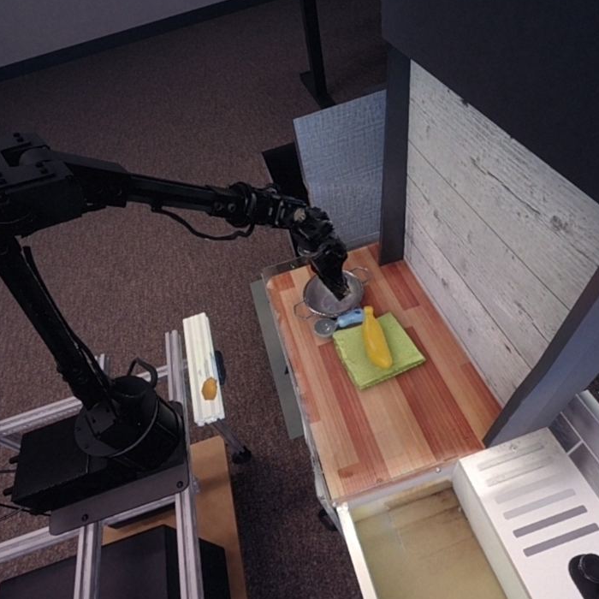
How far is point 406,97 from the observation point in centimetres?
47.3

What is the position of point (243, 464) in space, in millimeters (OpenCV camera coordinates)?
(-148, 436, 1043)

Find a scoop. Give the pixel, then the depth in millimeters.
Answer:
(326, 329), 623 millimeters

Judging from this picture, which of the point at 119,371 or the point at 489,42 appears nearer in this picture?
the point at 489,42

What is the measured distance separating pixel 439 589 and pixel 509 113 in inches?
20.83

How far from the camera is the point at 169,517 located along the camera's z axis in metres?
0.832

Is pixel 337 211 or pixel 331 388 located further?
pixel 337 211

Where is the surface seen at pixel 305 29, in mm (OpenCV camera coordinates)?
(33, -1331, 1958)

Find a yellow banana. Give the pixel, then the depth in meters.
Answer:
[379,359], 0.535 meters

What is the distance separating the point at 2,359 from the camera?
1.435 meters

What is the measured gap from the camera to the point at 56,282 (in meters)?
1.649

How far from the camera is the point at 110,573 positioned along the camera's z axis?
545 mm

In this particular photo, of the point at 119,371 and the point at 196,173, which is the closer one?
the point at 119,371

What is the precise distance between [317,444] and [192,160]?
189.2cm

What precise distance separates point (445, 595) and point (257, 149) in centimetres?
195.0

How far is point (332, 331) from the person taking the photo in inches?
24.14

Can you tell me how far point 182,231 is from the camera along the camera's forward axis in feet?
5.612

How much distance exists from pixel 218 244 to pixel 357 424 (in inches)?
48.37

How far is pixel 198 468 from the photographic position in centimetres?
88.5
